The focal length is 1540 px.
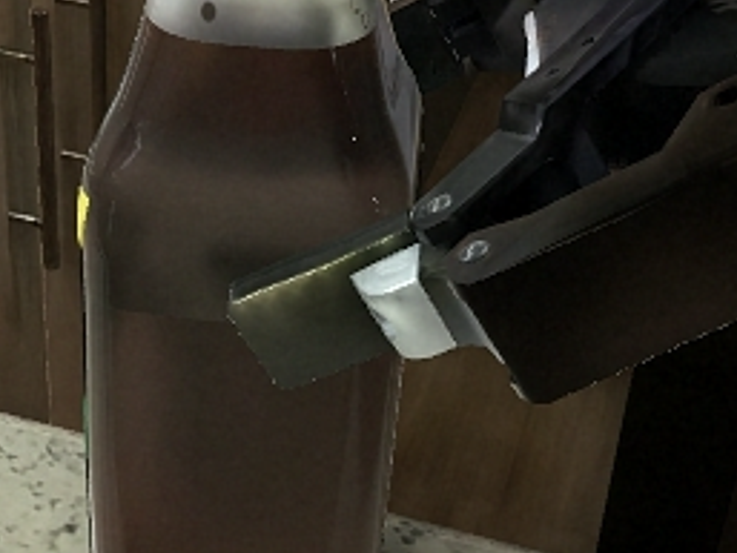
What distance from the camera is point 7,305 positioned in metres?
1.13

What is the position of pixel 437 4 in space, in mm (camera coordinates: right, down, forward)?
(15, -60, 341)

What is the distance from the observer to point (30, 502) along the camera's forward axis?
1.258 feet

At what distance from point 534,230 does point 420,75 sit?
0.12 m

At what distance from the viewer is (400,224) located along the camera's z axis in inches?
10.45

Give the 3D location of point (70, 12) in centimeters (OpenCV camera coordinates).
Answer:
(-22.2, -19.7, 113.3)

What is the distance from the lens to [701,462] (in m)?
0.94

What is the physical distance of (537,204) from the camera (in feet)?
0.89

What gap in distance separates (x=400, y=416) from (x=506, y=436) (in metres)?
0.12

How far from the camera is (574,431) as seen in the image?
1.79 metres

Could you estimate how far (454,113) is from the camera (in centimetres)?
223.3

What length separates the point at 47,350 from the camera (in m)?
1.24

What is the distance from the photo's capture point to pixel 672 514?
969 millimetres

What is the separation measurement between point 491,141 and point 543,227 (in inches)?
1.27

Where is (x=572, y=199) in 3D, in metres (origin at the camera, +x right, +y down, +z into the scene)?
(0.031, -0.012, 0.241)
